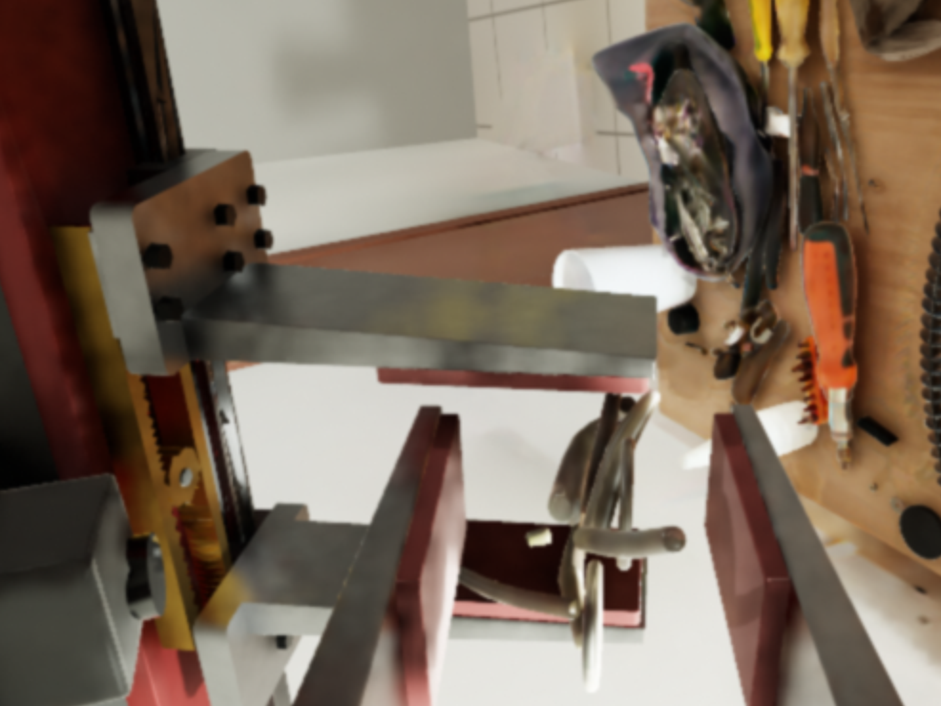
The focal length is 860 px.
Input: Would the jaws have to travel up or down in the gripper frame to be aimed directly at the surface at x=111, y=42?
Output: up
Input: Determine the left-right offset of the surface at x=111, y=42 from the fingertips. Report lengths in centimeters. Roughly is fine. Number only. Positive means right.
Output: -7
